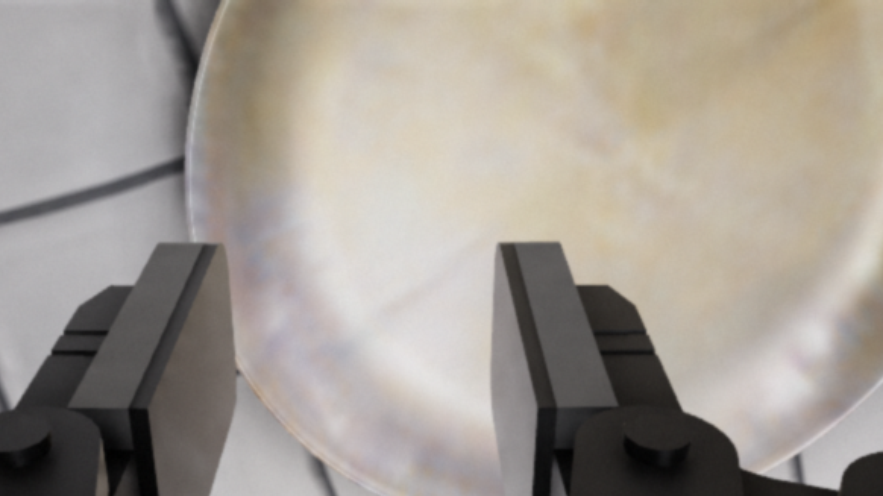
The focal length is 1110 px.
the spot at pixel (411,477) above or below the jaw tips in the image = below
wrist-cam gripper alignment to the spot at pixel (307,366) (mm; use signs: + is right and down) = [-12, 36]
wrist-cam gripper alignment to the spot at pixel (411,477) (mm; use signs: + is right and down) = [6, 60]
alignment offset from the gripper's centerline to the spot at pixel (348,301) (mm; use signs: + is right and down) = [-5, 26]
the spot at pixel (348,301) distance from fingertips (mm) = 68
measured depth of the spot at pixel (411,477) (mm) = 202
